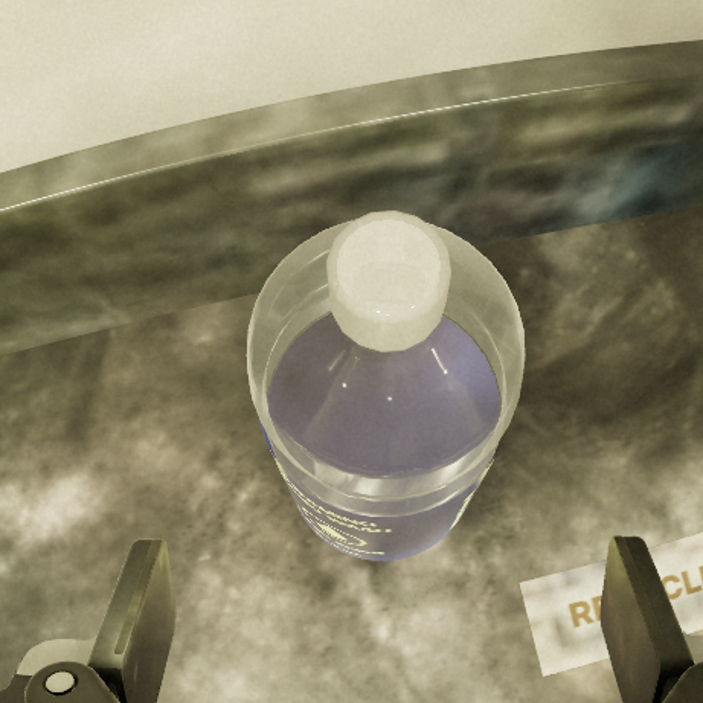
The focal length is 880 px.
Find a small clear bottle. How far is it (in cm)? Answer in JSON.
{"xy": [406, 458], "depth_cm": 18.3}
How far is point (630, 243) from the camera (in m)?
0.356
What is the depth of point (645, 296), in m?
0.349
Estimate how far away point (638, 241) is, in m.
0.356
